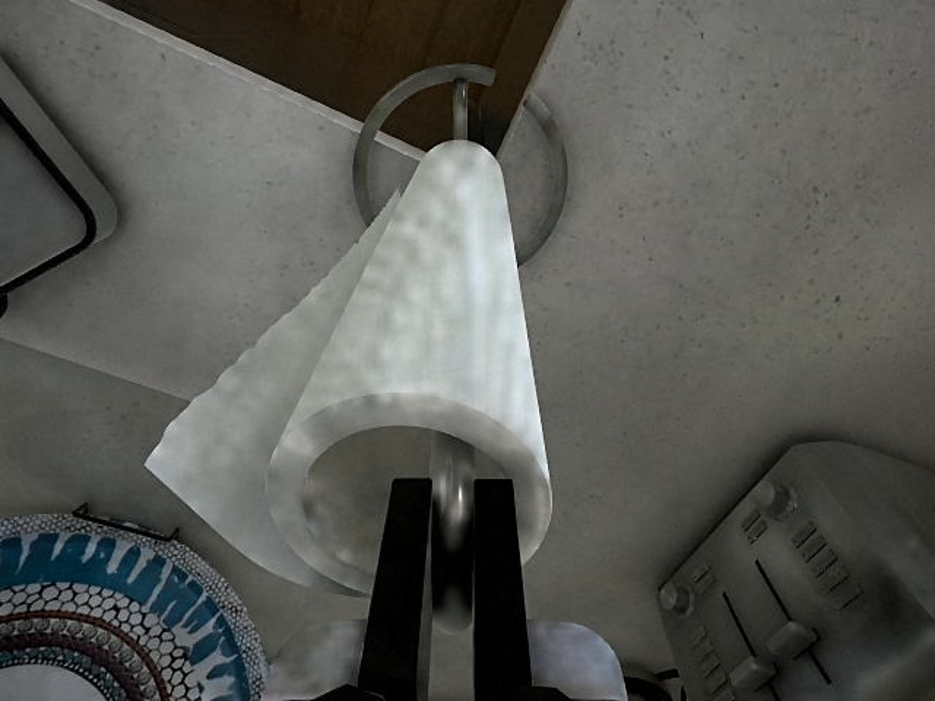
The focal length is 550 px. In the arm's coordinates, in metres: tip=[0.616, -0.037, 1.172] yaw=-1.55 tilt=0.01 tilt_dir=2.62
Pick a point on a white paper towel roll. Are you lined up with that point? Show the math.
White paper towel roll: at (320, 489)
Going straight down, the gripper lands at: (468, 78)
Offset right in the image ≈ -0.030 m
Offset up in the image ≈ -0.009 m
Image right, in the arm's axes = (cos(yaw), sin(yaw)) = (cos(-1.55), sin(-1.55)) = (0.021, -1.000)
Image up, in the arm's axes = (-sin(yaw), cos(yaw)) = (1.000, 0.021)
Move = offset right × image right + offset up × image up = -0.030 × (0.021, -1.000) + (-0.009) × (1.000, 0.021) = (-0.010, 0.030) m
Goal = tip + move = (0.616, -0.037) + (-0.010, 0.030) = (0.606, -0.007) m
Distance to move = √((-0.010)² + 0.030²) = 0.032 m
Lined up (within 0.02 m)? 0.032 ≥ 0.02, so no
